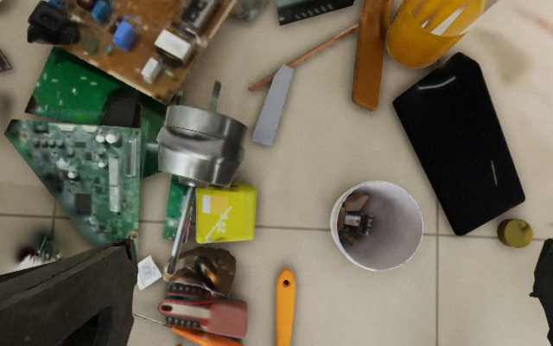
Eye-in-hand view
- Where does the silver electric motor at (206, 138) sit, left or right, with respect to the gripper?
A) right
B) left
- B
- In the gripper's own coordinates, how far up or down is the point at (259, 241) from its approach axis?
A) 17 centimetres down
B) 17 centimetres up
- A
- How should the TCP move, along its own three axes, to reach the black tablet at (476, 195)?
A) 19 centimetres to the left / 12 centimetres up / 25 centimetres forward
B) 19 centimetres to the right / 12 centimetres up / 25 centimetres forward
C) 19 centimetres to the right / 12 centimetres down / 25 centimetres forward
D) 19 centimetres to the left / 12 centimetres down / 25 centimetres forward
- C
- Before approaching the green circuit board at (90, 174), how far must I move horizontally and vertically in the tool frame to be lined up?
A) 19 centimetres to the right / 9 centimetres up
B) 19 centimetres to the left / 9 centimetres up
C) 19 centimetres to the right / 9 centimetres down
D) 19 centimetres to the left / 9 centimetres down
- D
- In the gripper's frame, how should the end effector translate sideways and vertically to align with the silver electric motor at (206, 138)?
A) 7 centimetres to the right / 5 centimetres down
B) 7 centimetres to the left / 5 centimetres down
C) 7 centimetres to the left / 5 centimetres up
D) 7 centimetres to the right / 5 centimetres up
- B
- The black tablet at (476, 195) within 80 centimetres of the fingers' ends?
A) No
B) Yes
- B
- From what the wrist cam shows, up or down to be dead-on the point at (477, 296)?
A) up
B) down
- B
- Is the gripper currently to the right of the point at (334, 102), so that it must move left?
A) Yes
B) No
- B
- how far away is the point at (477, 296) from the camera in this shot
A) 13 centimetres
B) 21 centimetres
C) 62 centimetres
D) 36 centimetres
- D
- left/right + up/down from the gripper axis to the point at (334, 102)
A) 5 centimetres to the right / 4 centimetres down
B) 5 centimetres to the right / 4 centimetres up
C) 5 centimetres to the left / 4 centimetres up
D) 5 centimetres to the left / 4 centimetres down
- A
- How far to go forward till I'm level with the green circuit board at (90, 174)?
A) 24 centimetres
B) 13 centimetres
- A
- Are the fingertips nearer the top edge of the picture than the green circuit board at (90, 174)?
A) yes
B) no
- B
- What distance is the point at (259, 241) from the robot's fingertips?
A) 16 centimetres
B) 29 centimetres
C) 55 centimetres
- B
